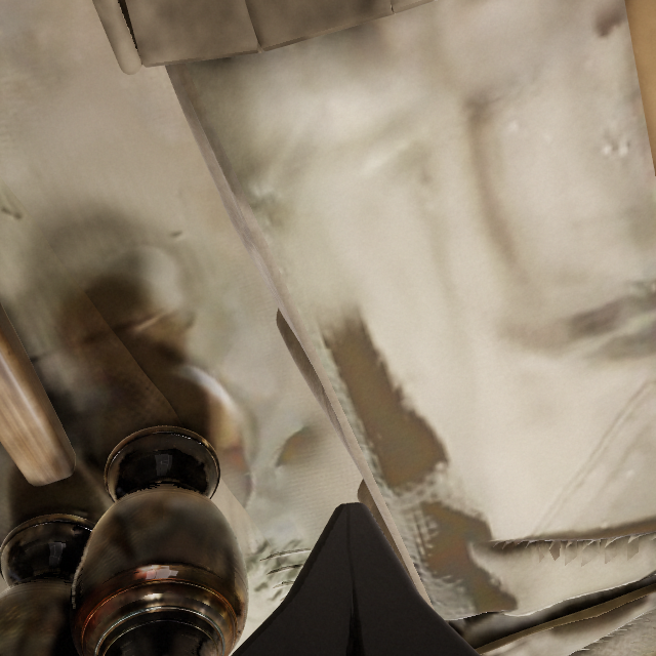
Q: Compute the lateral displacement of the surface at (515,614) from the center of the fingertips. Answer in cm. Answer in JSON. Use signs: + is right.
A: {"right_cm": 5.3}
Q: In the end effector frame, what up/down move lines me up with the surface at (578,607) in cm? Answer in JSON. Use signs: + is up.
A: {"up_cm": -10.1}
Q: Compute the depth of the surface at (92,122) in camera coordinates. Answer in cm. Answer in JSON.
A: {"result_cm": 40.1}
Q: Left or right: where is the surface at (578,607) relative to the jaws? Answer in JSON.
A: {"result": "right"}
Q: What's the planar correction from the current tool axis to the surface at (92,122) in cm? Answer in JSON. Use signs: + is right and up.
A: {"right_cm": -14.1, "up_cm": 0.8}
